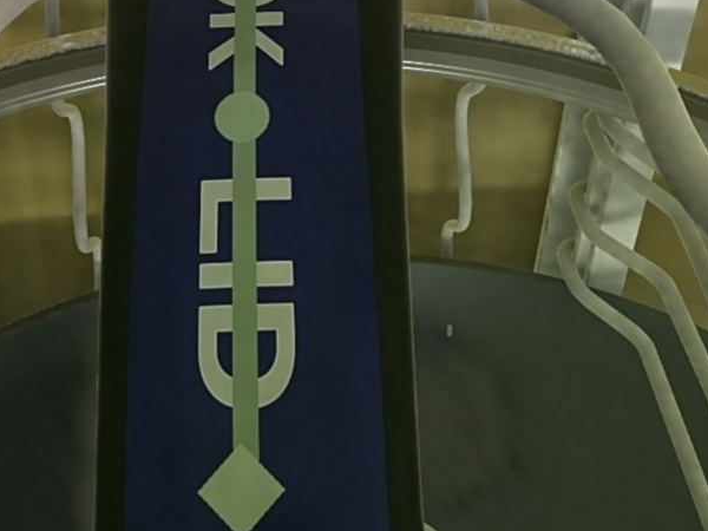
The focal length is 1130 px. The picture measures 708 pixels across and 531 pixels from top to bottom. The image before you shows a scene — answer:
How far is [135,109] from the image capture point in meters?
0.12

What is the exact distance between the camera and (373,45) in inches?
4.95

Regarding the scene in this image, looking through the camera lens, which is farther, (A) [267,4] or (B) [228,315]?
(A) [267,4]

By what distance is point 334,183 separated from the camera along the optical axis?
0.11 m

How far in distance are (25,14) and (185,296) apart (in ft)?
0.56

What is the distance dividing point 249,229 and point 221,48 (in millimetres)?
25

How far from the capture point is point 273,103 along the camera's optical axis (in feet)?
0.39

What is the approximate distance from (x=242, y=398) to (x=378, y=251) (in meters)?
0.02

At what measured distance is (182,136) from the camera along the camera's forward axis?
116mm

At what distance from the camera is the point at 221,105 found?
118 millimetres

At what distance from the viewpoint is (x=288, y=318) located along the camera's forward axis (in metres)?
0.11

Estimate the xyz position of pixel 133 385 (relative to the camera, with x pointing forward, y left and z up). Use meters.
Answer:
(0.104, 0.021, -0.011)

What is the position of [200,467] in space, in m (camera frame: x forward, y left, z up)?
(0.101, 0.014, -0.018)

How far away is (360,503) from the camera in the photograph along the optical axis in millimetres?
101

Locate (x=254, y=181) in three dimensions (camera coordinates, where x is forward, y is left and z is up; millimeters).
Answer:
(113, 10, 9)

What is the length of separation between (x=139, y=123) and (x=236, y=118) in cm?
1.0

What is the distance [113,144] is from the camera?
4.64 inches

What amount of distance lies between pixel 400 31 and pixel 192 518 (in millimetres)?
61

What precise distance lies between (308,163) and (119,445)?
0.111 ft
